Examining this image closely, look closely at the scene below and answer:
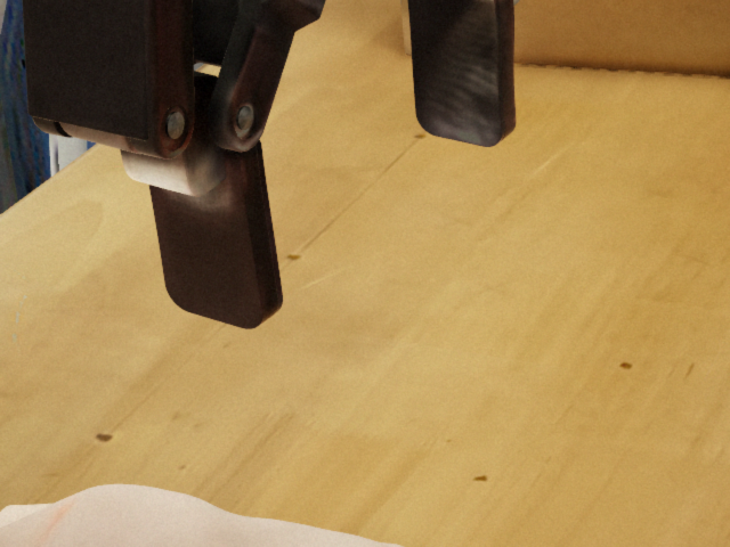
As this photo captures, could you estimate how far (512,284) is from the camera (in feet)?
2.78

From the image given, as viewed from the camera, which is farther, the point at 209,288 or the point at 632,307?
the point at 632,307

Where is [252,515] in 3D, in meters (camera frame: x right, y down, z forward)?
(-0.038, 0.083, 0.708)

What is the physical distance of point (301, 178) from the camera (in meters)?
0.96

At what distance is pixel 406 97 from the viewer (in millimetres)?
1034

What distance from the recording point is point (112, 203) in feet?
3.10

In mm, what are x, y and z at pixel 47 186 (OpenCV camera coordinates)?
(-149, -41, 968)

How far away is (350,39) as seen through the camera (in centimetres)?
111.3

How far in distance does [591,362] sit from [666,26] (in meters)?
0.29

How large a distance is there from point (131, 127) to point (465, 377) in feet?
1.51

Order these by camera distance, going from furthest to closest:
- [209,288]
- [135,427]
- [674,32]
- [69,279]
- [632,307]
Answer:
[674,32] → [69,279] → [632,307] → [135,427] → [209,288]

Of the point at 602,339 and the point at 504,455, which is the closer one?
the point at 504,455

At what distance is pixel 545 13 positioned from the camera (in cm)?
103.9

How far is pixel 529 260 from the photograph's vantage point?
34.04 inches

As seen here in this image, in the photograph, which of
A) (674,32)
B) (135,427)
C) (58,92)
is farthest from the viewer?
(674,32)

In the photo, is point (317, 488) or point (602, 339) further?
point (602, 339)

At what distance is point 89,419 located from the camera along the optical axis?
0.77 metres

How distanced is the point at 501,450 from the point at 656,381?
0.07 m

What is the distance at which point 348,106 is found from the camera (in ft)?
3.38

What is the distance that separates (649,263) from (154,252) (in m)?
0.21

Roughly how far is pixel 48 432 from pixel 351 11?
44.9cm

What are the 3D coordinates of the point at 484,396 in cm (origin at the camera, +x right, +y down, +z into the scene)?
(4.4, 4.6, 76.9)

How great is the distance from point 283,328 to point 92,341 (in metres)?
0.08
